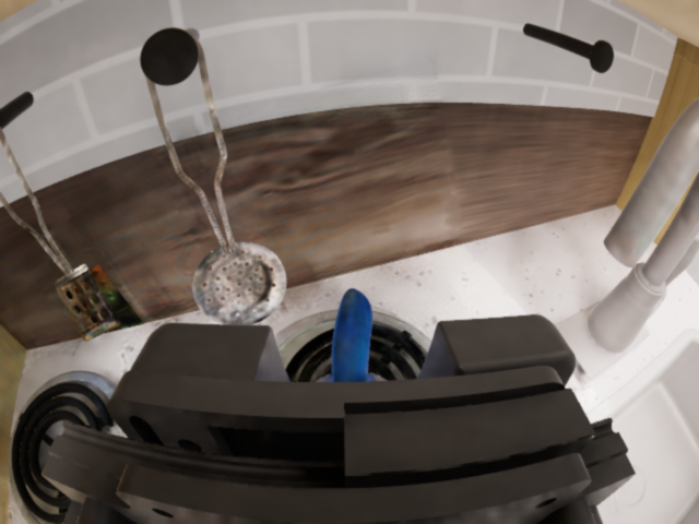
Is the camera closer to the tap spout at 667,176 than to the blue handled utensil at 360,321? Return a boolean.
True
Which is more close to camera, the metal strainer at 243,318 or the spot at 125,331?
Between the metal strainer at 243,318 and the spot at 125,331, the one that comes first in depth is the metal strainer at 243,318.
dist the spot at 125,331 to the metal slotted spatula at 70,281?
A string stretched from the spot at 125,331 to the metal slotted spatula at 70,281 would measure 10.7 cm.
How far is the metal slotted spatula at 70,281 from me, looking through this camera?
The camera is separated from the metal slotted spatula at 70,281 by 13.7 cm.
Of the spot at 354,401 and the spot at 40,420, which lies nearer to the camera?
Comparing the spot at 354,401 with the spot at 40,420, the nearer to the camera is the spot at 354,401.
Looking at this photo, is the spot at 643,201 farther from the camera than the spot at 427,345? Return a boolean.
False
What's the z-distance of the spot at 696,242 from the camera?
The camera depth at the spot at 696,242 is 14.8 cm.
